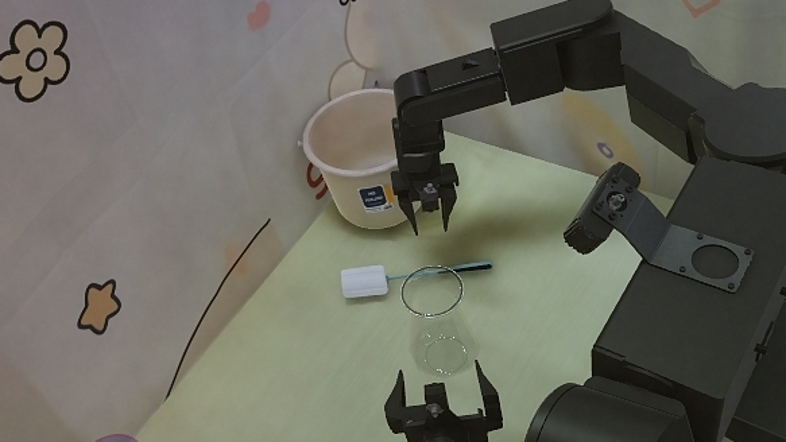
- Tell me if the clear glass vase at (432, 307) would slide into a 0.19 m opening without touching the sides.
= yes
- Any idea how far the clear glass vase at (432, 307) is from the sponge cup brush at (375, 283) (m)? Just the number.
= 0.14
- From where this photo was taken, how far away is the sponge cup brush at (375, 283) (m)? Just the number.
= 1.44
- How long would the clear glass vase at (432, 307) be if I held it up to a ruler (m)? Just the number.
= 0.18
